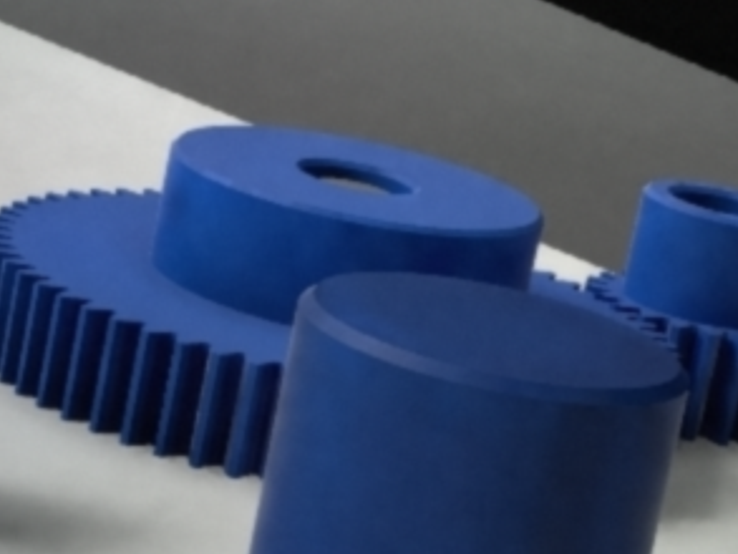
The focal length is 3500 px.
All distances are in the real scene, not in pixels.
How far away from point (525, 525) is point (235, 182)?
0.541 feet

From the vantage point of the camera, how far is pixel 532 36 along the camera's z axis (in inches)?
23.12

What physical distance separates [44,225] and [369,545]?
0.593 feet

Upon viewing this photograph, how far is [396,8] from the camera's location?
58.6 centimetres

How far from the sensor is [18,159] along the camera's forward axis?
38.1 centimetres

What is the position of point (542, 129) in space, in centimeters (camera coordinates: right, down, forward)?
(2.5, -2.1, 50.5)

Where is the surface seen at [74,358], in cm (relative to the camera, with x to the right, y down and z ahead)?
(-2.4, 0.7, 28.8)

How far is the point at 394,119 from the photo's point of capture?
489mm

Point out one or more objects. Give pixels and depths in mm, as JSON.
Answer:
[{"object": "small blue gear", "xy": [706, 275], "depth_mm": 323}]

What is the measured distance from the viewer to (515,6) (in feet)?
2.023

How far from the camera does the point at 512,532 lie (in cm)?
13.3

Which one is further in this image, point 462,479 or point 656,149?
point 656,149

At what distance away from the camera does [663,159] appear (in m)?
0.501

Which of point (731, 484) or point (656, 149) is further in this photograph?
point (656, 149)

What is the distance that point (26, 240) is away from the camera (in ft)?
1.001
